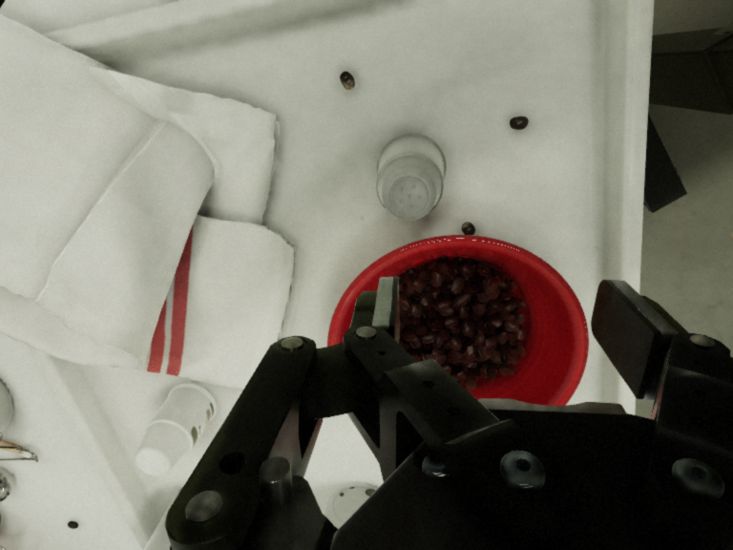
Input: What is the distance between the camera and the dark beans at (463, 316)?
1) 165 millimeters 2) 325 millimeters 3) 1266 millimeters 4) 641 millimeters
Output: 2
Input: Of the small grey bottle at (417, 189) and point (679, 535), which sits deeper in the scene?
1) the small grey bottle at (417, 189) 2) point (679, 535)
Output: 1
Input: Along the viewing direction, how far away is point (48, 318)?
1) 540 millimeters 2) 324 millimeters 3) 900 millimeters 4) 1499 millimeters
Output: 2
Input: what is distance of point (105, 163) to the camera
1) 154 millimeters 2) 509 millimeters 3) 280 millimeters 4) 85 millimeters
Output: 3
Input: Is point (265, 14) less than 500 millimeters out from the lens?
1) Yes 2) No
Output: 1
